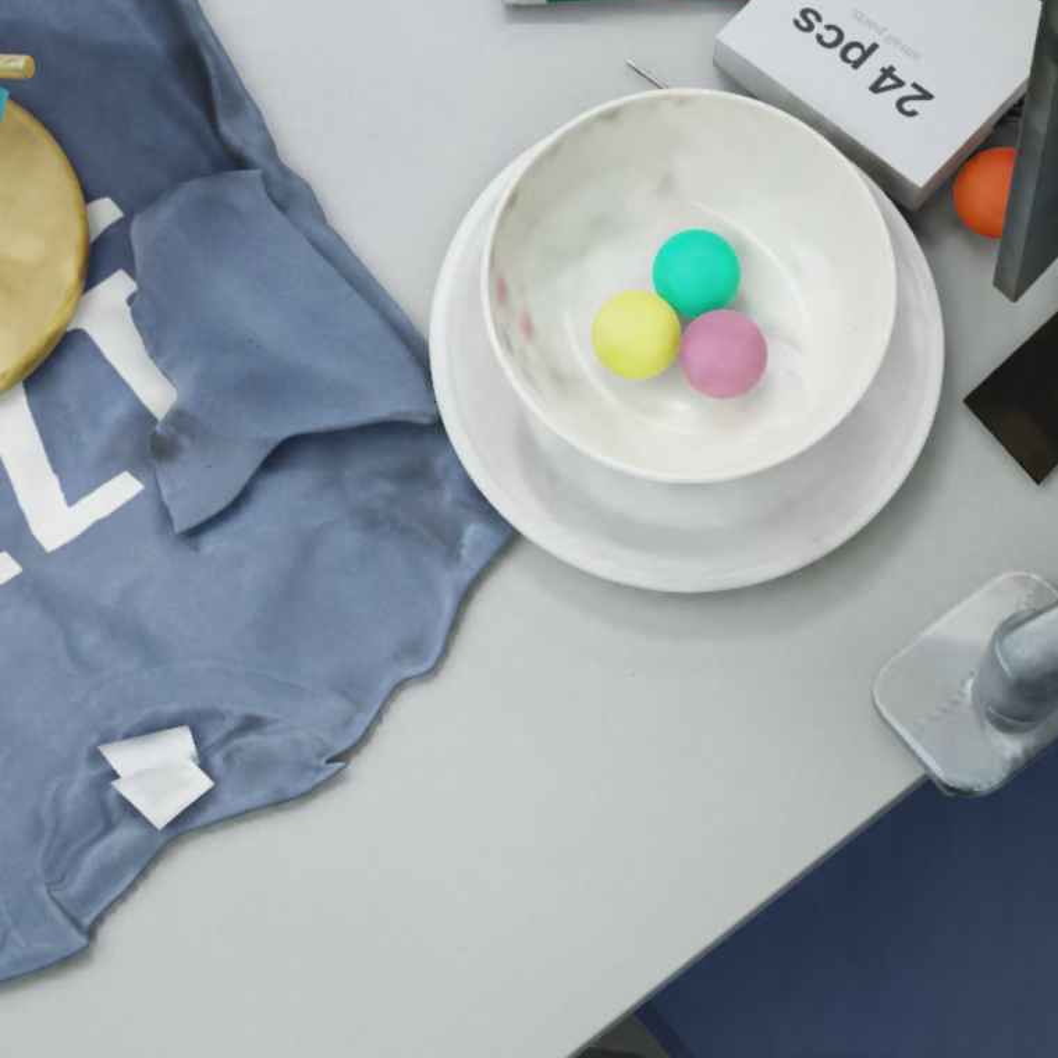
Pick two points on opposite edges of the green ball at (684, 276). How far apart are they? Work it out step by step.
Real size ~ 3.9 cm
Opposite edges: (654, 287), (737, 257)
Size in pixels = sqrt((737 - 654)**2 + (287 - 257)**2) = 88 px
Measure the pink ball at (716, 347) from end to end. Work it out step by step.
Real size ~ 3.9 cm
Opposite edges: (691, 322), (754, 385)
Size in pixels = sqrt((754 - 691)**2 + (385 - 322)**2) = 89 px
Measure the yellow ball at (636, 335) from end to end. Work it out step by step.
Real size ~ 3.9 cm
Opposite edges: (636, 289), (636, 380)
Size in pixels = 380 - 289 = 91 px
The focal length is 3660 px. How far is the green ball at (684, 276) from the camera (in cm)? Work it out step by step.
Distance from the camera = focal length * real size / size in pixels = 3660 * 3.9 / 88 = 162.2 cm
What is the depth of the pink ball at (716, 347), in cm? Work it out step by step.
Distance from the camera = focal length * real size / size in pixels = 3660 * 3.9 / 89 = 160.4 cm
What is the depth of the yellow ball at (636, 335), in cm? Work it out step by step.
Distance from the camera = focal length * real size / size in pixels = 3660 * 3.9 / 91 = 156.9 cm
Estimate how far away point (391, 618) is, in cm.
159.1
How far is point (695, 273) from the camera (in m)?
1.595
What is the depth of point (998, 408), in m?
1.633
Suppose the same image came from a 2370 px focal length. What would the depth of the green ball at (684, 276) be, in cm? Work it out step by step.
Distance from the camera = focal length * real size / size in pixels = 2370 * 3.9 / 88 = 105.0 cm
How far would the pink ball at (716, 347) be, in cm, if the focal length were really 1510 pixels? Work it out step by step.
Distance from the camera = focal length * real size / size in pixels = 1510 * 3.9 / 89 = 66.2 cm
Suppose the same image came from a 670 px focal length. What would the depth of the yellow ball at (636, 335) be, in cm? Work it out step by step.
Distance from the camera = focal length * real size / size in pixels = 670 * 3.9 / 91 = 28.7 cm
